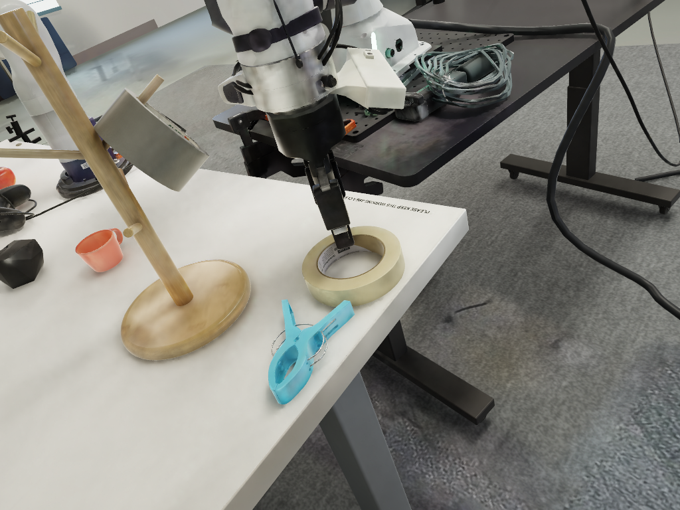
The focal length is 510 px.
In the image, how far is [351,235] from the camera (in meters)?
0.592

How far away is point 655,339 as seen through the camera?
4.151 ft

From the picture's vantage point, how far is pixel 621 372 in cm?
122.0

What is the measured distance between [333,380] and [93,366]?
0.971 ft

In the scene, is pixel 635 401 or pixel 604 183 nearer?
pixel 635 401

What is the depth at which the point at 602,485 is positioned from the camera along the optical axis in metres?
1.034

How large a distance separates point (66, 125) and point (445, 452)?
3.409 feet

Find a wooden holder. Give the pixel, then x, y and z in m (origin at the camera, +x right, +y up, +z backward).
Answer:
(180,320), at (-0.184, -0.076, -0.589)

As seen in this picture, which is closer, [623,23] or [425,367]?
[623,23]

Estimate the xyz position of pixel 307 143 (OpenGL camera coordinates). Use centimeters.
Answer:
(-3.3, 11.3, -51.3)

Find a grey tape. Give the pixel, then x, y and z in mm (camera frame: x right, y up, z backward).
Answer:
[139, 130], at (-186, 116, -472)

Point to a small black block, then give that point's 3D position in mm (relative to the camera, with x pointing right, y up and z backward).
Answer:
(19, 268), at (-486, -21, -772)

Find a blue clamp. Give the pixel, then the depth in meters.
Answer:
[297,342], 0.496 meters

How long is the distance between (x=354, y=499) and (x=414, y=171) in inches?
31.40

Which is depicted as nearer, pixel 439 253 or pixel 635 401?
pixel 439 253

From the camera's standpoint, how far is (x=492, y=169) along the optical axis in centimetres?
209.1

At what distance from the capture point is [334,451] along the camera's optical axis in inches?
27.77

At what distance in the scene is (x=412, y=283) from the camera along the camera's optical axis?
56.6cm

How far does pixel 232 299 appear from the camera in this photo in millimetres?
593

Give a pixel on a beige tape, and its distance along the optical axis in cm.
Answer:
[317,285], 55.3 cm

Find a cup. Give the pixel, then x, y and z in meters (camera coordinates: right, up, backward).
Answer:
(101, 256), at (-0.345, -0.002, -0.735)

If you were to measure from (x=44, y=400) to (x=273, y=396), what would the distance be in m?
0.277

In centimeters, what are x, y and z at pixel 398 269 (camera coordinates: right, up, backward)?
(6.3, -1.6, -55.4)
